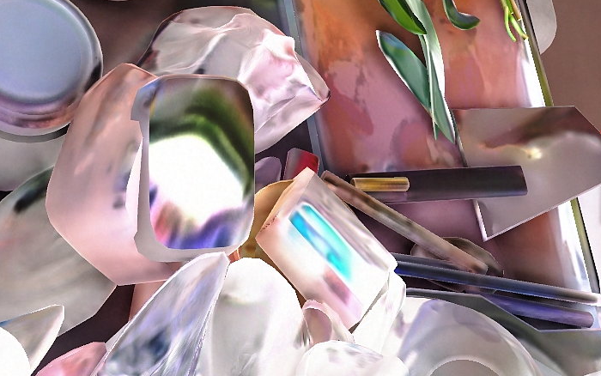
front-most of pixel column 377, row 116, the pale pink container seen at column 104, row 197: The pale pink container seen at column 104, row 197
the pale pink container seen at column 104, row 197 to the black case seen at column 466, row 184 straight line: 33.9 centimetres
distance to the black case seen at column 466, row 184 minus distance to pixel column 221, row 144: 20.3 centimetres
